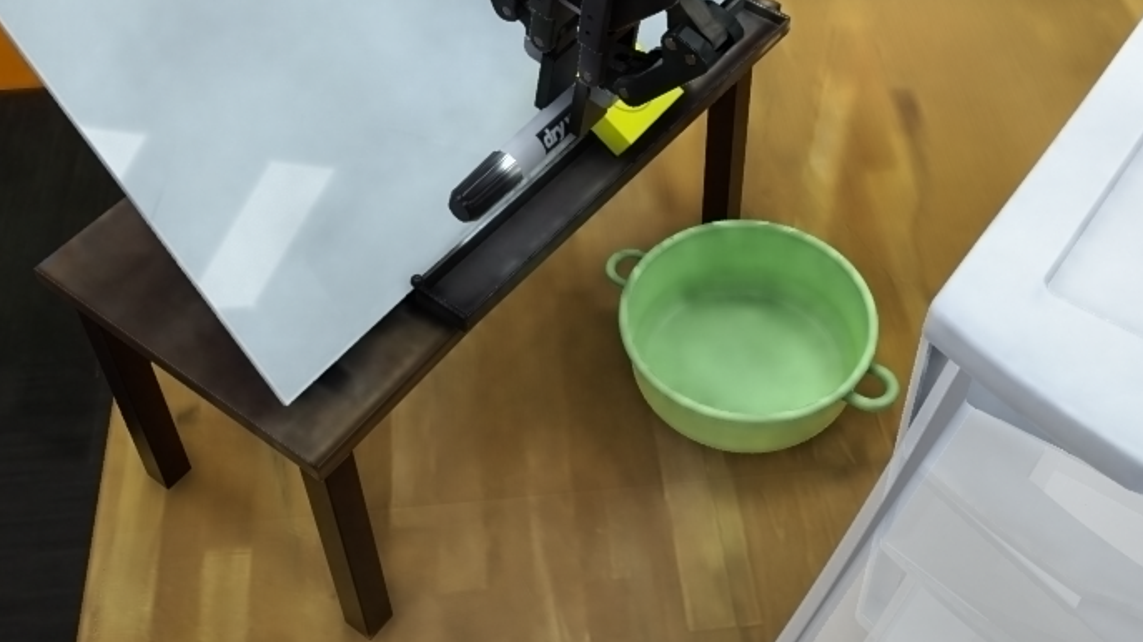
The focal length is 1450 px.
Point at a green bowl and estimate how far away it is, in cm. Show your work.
Location: (749, 363)
Endpoints: (634, 371), (871, 294)
Apparent size = sqrt((871 - 634)**2 + (371 - 294)**2) = 249 px
Real size ~ 15.6 cm
Distance = focal length * real size / apparent size = 1450 * 15.6 / 249 = 90.8 cm
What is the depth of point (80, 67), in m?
0.621
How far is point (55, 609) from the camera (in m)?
1.606
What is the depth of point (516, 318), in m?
0.954
